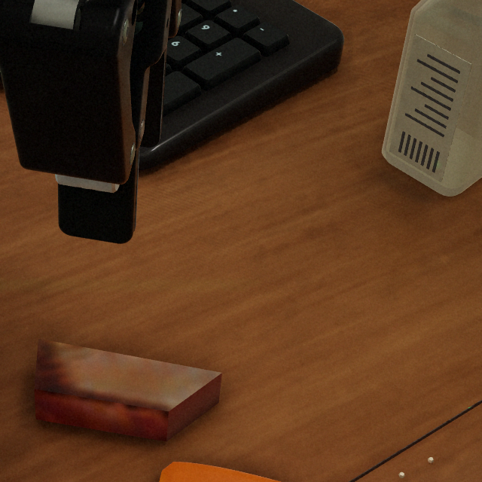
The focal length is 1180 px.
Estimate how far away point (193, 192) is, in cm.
49.4
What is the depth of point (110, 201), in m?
0.333
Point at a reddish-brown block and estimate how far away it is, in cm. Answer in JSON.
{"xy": [59, 398], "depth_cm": 39.1}
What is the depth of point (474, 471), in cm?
40.0
